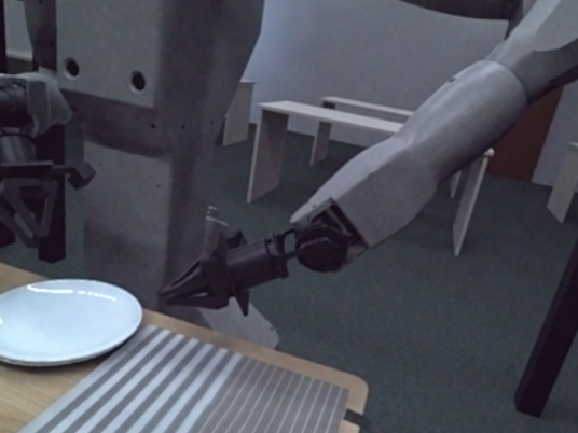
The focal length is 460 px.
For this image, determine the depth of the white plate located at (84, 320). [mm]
642 mm
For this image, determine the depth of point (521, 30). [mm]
596 mm
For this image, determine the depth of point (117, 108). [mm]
745 mm
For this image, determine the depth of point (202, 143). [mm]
880 mm
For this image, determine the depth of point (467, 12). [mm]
682 mm
